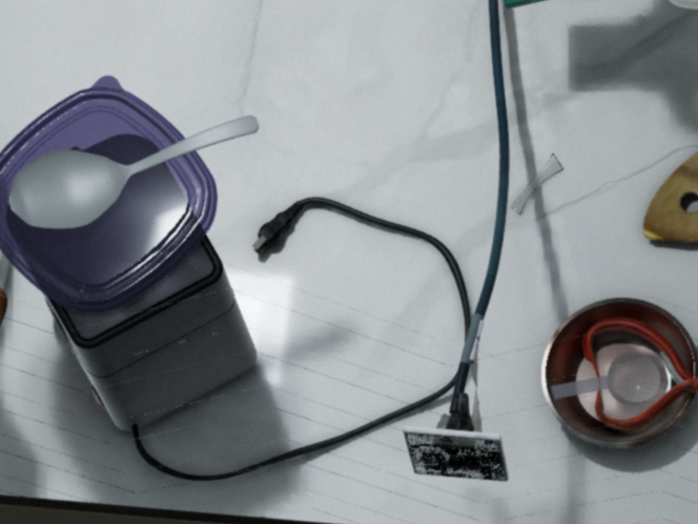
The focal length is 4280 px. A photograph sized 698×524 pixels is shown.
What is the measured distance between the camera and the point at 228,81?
378.8 cm

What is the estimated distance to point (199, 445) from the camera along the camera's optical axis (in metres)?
3.68

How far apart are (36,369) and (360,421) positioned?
28.7 cm

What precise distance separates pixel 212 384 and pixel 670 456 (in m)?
0.40

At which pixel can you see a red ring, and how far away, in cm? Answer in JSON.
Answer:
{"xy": [694, 386], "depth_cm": 362.5}

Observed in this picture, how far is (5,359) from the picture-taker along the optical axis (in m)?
3.72

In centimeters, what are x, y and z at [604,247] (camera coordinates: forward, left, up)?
(370.8, -22.2, 1.2)

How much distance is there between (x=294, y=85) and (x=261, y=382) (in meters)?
0.28

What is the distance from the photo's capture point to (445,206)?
3733 mm

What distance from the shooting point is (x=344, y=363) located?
12.123 feet

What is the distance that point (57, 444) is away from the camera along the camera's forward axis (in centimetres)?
369.5

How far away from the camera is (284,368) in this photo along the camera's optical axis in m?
3.70

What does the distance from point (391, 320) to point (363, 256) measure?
64 mm

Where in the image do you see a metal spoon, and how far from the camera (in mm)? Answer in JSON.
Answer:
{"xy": [34, 197], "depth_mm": 3481}

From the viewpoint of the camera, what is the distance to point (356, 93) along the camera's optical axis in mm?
3774

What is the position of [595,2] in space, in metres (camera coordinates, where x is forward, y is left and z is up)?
(3.781, -0.218, 0.229)
